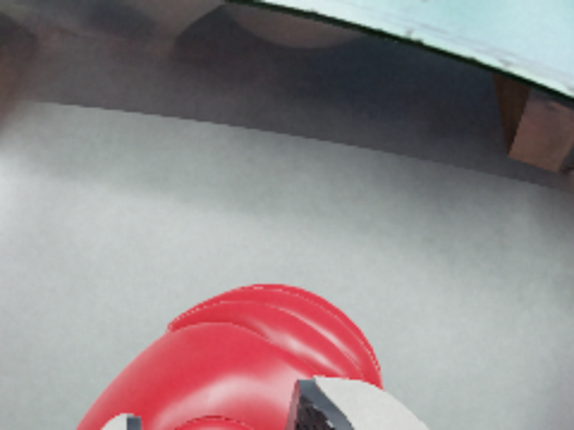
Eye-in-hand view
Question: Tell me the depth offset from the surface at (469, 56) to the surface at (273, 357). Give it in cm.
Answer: -8.9

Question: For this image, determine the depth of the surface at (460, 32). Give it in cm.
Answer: 21.9

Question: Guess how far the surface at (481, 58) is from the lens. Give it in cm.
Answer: 21.5

